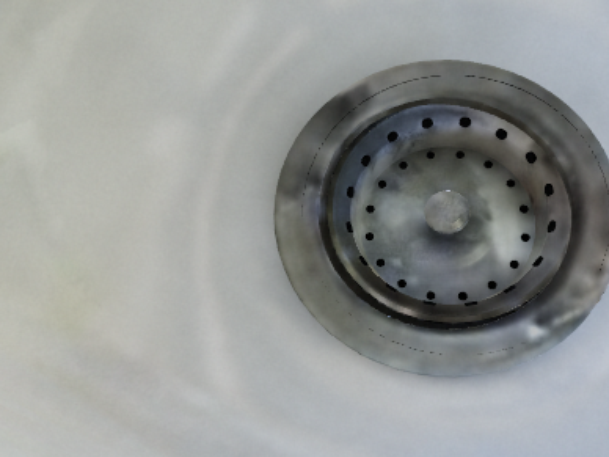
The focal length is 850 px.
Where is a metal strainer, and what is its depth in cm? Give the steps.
Location: (459, 212)
Edge pixels: (326, 214), (571, 214)
Size in pixels = 571 - 326 = 245 px
True size ≈ 8.1 cm
Depth = focal length · true size / size in pixels = 850 · 8.1 / 245 = 28.1 cm
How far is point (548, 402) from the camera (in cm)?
25.8
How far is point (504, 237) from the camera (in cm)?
29.9
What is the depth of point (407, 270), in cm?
30.0
